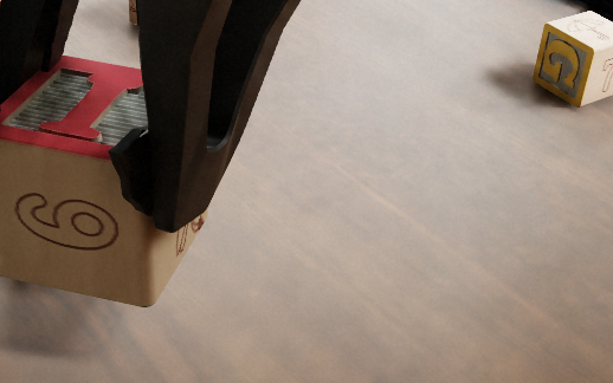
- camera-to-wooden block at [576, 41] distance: 411 millimetres
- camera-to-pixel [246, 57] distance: 160 millimetres
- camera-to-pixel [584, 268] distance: 330 millimetres
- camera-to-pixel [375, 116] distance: 406 millimetres
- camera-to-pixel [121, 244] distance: 159 millimetres
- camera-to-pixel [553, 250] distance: 338 millimetres
